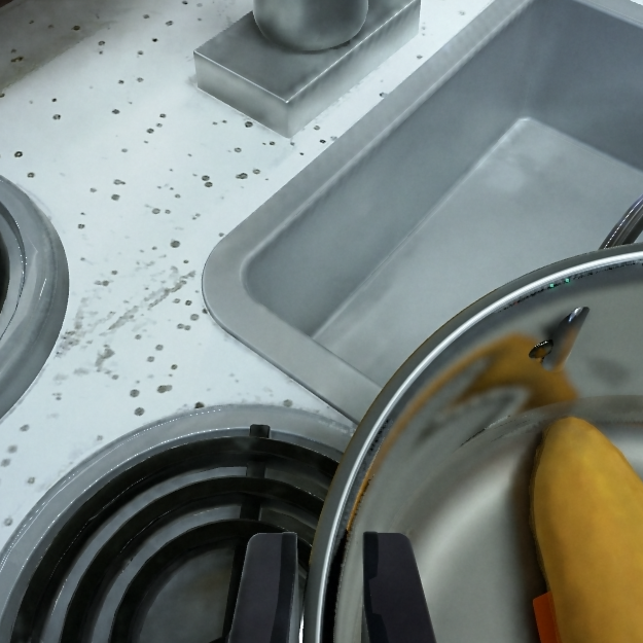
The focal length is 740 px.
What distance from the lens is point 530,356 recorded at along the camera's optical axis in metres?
0.136

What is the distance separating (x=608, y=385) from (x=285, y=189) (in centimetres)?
15.3

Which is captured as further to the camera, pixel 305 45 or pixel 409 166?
pixel 409 166

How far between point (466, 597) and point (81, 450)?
0.122 m

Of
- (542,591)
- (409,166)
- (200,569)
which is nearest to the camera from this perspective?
(542,591)

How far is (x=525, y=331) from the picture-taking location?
12.8 centimetres

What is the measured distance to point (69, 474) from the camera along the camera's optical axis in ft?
0.663

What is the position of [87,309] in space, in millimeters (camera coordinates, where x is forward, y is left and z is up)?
(246, 78, 4)

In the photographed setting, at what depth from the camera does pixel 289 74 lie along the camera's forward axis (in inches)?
11.36

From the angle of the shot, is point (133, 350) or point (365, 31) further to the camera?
point (365, 31)

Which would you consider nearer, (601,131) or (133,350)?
(133,350)

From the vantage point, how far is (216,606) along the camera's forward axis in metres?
0.187

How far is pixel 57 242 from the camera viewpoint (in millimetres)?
255

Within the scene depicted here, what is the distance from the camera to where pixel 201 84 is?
30.7 cm

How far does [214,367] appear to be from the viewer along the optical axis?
23.4 centimetres

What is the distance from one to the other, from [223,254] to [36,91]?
123mm

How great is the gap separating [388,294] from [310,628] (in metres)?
0.247

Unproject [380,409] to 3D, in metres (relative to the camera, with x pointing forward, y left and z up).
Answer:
(0.108, -0.009, -0.013)

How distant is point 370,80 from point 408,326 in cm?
10.6

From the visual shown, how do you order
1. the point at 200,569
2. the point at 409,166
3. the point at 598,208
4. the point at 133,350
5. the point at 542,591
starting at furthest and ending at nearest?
the point at 598,208 > the point at 409,166 > the point at 133,350 > the point at 200,569 > the point at 542,591

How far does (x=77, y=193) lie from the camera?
275mm

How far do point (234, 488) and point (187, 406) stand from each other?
0.138ft

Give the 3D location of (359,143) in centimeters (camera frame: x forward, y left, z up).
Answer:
(28.9, -1.5, 7.0)
